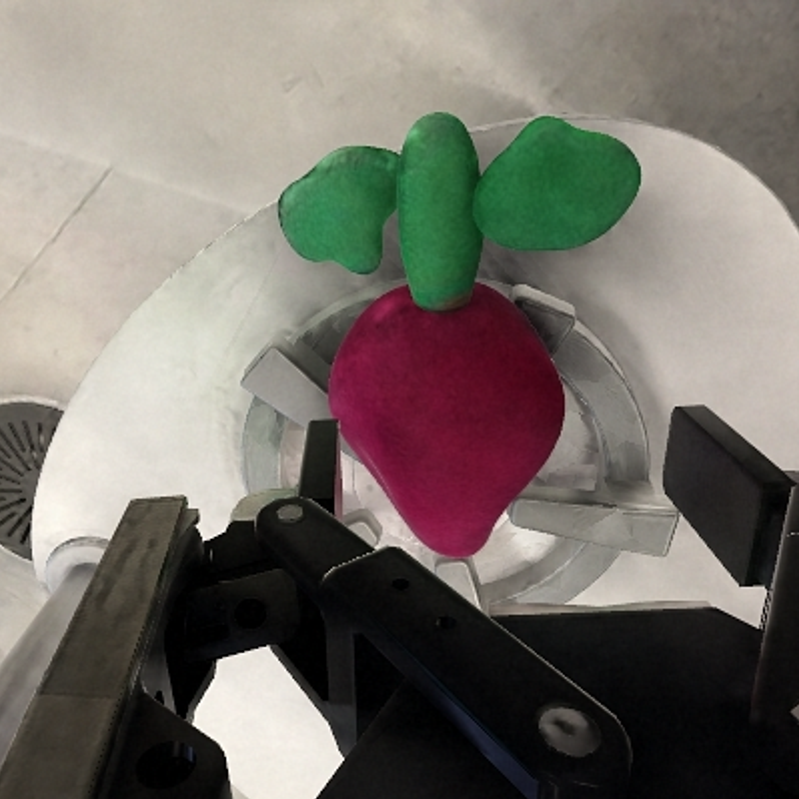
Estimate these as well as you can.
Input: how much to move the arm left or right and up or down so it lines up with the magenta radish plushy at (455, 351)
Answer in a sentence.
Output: It needs 0.009m left and 0.018m up.
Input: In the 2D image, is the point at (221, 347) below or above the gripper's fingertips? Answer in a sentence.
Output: The point at (221, 347) appears above the gripper's fingertips in the 2D image.
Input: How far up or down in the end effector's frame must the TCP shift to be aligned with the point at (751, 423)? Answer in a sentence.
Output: It's 0.020m down.
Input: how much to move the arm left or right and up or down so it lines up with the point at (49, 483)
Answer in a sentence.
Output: It needs 0.147m left and 0.061m down.
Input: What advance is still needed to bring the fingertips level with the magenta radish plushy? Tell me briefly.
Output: About 0.006m.
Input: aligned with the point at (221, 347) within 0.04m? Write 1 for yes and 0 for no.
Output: 0
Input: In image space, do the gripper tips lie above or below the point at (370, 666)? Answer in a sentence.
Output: In the picture, the gripper tips are above the point at (370, 666).
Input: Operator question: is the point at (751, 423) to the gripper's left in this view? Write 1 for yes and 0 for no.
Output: 0
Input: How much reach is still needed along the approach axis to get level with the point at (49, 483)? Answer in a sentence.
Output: It's 0.078m.
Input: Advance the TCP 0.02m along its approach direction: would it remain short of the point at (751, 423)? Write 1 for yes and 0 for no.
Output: 1
